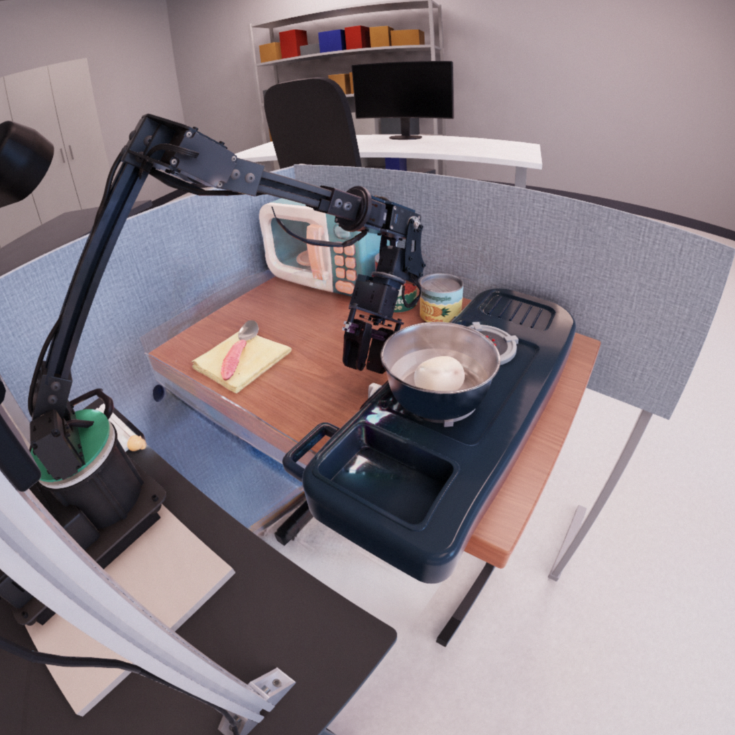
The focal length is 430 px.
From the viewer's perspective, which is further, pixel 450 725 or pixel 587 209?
pixel 450 725

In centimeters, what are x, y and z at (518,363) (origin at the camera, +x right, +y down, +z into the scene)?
(17.9, -0.6, 49.0)

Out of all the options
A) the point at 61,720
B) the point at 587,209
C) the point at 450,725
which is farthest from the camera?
the point at 450,725

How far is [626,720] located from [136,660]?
1.117m

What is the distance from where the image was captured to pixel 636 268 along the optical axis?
19.97 inches

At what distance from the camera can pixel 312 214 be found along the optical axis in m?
0.664

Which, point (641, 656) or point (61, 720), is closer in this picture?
point (61, 720)

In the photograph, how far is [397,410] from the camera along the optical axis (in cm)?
43.9

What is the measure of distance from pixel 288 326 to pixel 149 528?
381 millimetres

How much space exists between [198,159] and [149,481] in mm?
308

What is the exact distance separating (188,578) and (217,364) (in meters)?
0.317

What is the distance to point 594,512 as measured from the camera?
2.558 ft

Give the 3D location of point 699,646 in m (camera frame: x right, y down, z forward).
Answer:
(0.888, 0.724, 0.723)

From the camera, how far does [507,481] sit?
1.328 ft

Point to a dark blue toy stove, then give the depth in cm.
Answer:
(405, 510), 37.2 cm

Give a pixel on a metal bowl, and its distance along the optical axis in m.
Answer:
(429, 405), 0.388 m

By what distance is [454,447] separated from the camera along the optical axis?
15.28 inches

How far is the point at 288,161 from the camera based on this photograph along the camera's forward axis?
5.460 ft

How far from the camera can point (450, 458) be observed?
378 millimetres
